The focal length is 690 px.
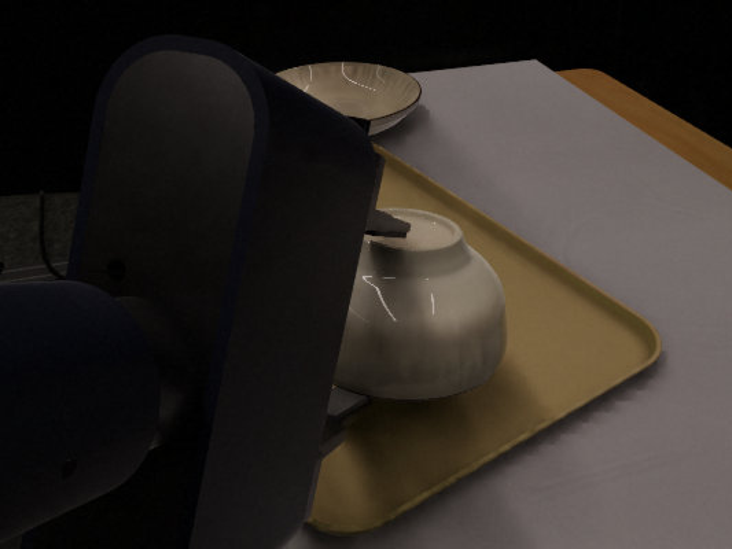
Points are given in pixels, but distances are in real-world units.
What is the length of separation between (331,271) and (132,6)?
1.603 metres

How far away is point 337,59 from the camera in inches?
71.07

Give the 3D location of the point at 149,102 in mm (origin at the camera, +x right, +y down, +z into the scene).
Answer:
(-51, -41, 163)

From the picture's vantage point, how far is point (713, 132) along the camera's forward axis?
5.379ft

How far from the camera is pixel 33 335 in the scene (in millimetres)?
116

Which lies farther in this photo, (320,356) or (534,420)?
(534,420)

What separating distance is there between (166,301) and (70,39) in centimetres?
168.6

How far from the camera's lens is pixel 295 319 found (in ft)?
0.632

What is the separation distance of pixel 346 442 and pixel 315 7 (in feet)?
5.035

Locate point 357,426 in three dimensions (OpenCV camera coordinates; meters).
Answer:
(-0.005, 0.087, 0.394)

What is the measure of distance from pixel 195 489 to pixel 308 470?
7.6cm

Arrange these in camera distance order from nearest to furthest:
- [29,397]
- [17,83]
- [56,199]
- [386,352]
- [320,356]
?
1. [29,397]
2. [320,356]
3. [386,352]
4. [17,83]
5. [56,199]

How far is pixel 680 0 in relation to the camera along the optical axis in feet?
5.298

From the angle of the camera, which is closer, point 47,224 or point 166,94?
point 166,94

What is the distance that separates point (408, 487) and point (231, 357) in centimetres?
22.6

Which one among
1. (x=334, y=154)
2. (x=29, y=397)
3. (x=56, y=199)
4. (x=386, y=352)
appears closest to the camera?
(x=29, y=397)

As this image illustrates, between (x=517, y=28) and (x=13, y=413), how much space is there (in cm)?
189.0

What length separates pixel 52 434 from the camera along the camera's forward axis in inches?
4.46

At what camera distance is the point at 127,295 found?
167 mm

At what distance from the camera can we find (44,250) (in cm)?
157.6

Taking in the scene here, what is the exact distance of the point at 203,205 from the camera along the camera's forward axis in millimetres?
159

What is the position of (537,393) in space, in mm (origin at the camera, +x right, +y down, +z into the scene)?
(104, 72, 415)

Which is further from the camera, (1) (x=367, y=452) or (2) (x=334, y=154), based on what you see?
(1) (x=367, y=452)
